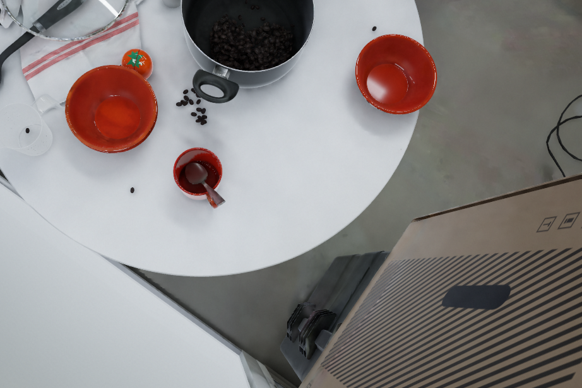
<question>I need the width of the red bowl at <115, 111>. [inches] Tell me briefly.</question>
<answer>The estimated width of the red bowl at <115, 111> is 6.4 inches.</answer>
